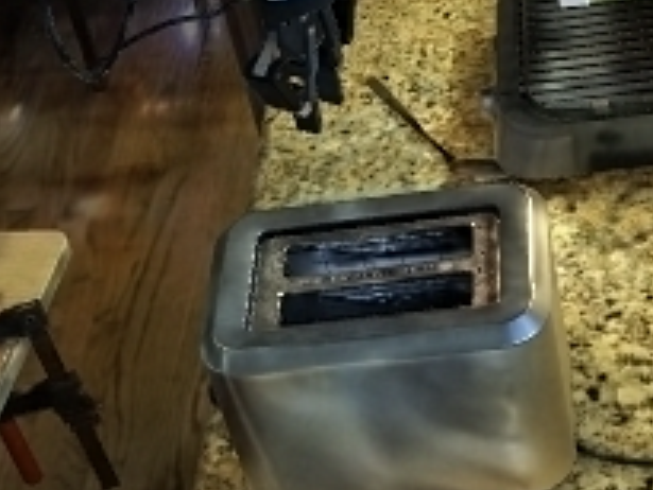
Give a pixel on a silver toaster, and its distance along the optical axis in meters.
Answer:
(393, 345), 1.285 meters

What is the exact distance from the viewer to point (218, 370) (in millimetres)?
1312

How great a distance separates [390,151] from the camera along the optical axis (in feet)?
5.844

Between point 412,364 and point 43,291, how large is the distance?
0.676 meters

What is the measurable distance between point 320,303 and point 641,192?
420 millimetres

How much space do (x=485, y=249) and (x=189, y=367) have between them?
1664mm

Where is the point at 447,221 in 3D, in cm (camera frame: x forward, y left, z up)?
(138.7, -9.4, 1.9)

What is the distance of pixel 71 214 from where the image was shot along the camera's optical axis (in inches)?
131.90

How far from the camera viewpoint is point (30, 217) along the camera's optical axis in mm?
3368

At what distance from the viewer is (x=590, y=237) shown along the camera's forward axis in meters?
1.623

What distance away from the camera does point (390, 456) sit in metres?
1.354

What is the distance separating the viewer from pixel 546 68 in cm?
167.9

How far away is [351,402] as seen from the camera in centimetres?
131.7

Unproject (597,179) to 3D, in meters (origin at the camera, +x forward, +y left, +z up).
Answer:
(1.683, -0.256, 0.062)
